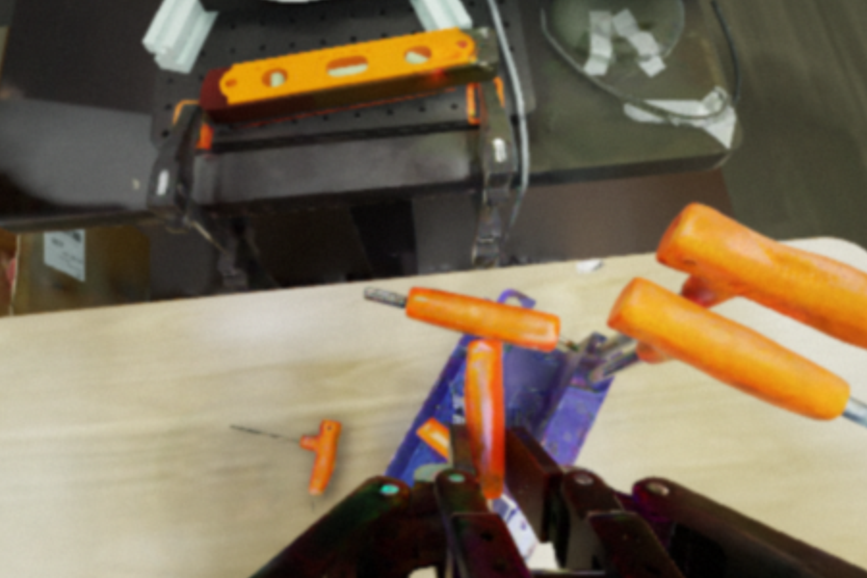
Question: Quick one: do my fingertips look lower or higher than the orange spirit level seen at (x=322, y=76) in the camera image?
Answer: lower

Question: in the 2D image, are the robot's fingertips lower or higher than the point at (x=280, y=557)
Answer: higher

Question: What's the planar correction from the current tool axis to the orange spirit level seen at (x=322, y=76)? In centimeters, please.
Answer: left: 8.8; up: 19.5

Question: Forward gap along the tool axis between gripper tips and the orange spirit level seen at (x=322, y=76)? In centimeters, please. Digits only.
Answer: 20.9

